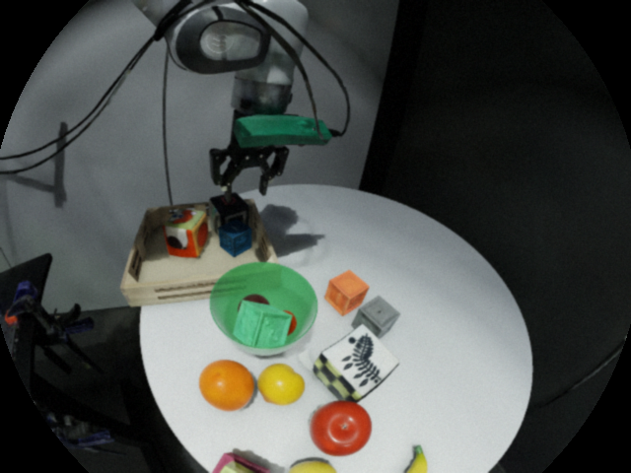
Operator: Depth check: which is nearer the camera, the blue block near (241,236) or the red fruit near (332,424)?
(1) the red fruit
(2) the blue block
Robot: (1) the red fruit
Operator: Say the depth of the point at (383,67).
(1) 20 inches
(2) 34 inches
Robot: (2) 34 inches
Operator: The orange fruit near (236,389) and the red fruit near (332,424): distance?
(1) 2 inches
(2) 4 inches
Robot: (2) 4 inches
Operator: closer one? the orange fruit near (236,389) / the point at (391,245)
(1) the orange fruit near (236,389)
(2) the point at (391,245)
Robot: (1) the orange fruit near (236,389)
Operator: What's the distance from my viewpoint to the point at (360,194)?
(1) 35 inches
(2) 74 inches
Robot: (1) 35 inches
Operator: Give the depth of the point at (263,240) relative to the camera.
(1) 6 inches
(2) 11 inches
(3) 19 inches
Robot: (3) 19 inches
